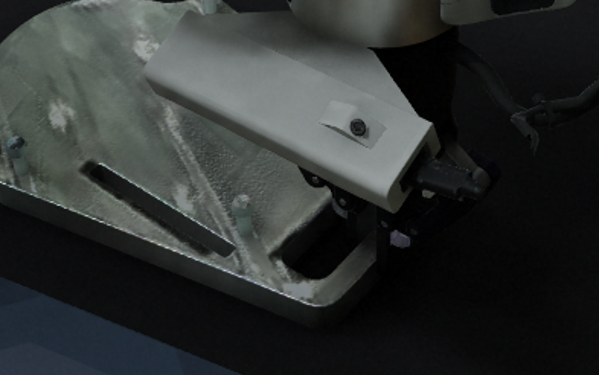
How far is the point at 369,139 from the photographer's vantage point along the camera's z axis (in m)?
0.67

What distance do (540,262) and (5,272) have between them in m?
0.29

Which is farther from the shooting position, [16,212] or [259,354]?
[16,212]

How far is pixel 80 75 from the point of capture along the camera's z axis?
948 millimetres

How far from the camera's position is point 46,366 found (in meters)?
0.78

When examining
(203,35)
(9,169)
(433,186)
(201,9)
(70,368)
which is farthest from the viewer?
(201,9)

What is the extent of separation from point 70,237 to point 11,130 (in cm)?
7.5

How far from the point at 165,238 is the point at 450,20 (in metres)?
0.23

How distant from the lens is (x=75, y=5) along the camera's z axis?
0.99 metres

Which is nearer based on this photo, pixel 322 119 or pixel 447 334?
pixel 322 119

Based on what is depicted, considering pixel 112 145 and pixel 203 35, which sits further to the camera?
pixel 112 145

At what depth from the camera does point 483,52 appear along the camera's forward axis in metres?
0.98

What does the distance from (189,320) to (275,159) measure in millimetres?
107

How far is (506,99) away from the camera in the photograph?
0.71 metres

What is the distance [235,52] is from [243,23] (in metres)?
0.02

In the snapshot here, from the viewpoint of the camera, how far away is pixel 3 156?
90.7cm

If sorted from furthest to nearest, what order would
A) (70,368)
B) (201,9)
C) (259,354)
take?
(201,9) → (259,354) → (70,368)

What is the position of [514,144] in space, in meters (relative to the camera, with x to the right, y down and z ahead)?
(0.124, -0.025, 0.929)

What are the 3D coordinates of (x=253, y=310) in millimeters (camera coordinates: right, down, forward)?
(-24, 65, 857)

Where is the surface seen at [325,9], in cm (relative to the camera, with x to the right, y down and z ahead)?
(1.1, -7.7, 70.1)

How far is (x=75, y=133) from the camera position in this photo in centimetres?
91.7

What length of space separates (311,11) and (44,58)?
29.4 cm

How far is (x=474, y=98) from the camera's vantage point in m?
0.95
